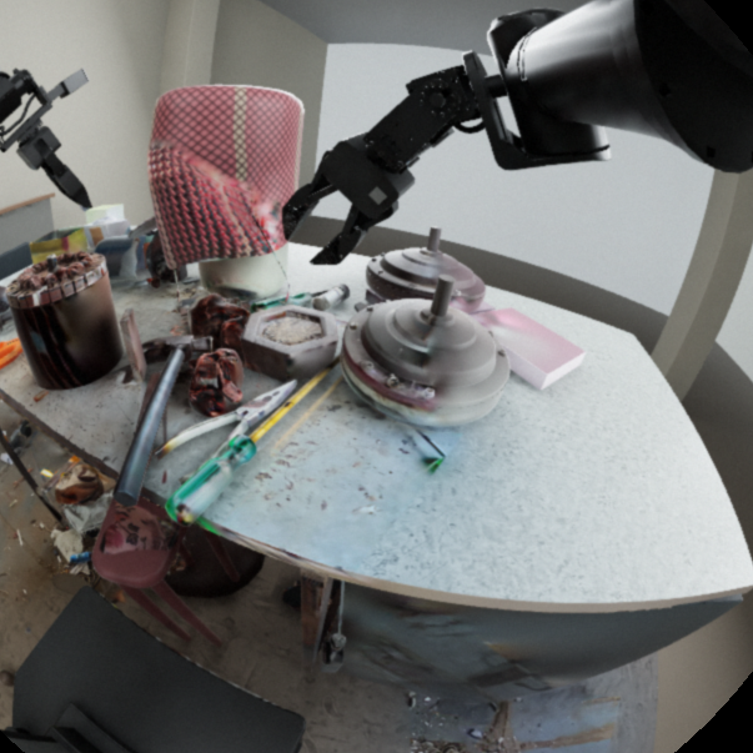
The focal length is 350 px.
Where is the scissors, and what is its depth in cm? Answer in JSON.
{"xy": [4, 355], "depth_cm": 33.3}
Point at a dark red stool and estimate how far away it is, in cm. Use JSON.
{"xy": [126, 541], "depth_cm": 43.4}
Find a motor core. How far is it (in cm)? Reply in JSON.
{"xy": [50, 341], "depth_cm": 27.5}
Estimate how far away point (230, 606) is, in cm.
80.0
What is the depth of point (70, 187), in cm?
38.0
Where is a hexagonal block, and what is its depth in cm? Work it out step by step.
Position in the image: (307, 349)
Edges: (242, 349), (338, 337)
Size in the image = √((338 − 242)² + (349 − 337)²) = 97 px
Physical size ≈ 10.6 cm
Distance from the camera = focal length × physical size ÷ size in the image = 350 × 10.6 ÷ 97 = 38.2 cm
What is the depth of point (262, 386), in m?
0.366
